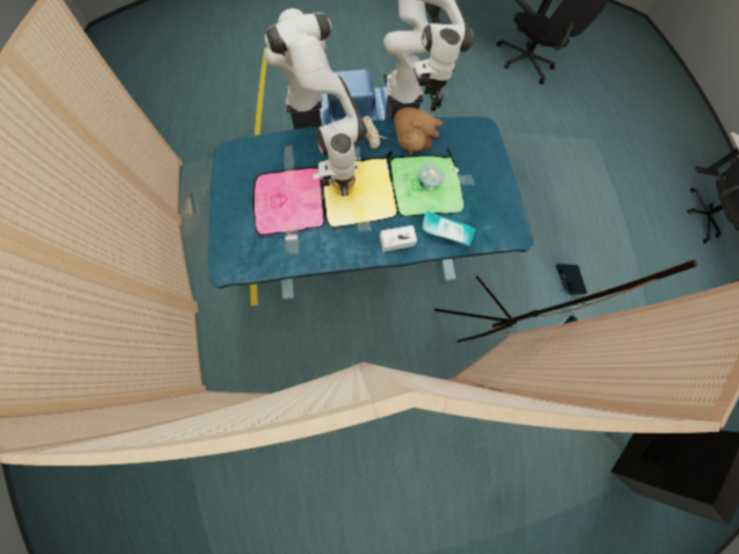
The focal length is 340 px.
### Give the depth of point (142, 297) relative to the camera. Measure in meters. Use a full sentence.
In camera coordinates, point (142, 297) has a depth of 1.33 m.

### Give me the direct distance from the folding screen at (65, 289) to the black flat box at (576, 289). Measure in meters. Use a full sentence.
Going straight from the folding screen at (65, 289) to the black flat box at (576, 289) covers 2.76 m.

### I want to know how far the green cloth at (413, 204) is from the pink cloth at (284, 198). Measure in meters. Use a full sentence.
The real-world distance between the green cloth at (413, 204) and the pink cloth at (284, 198) is approximately 0.54 m.

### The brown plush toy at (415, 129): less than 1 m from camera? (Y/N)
N

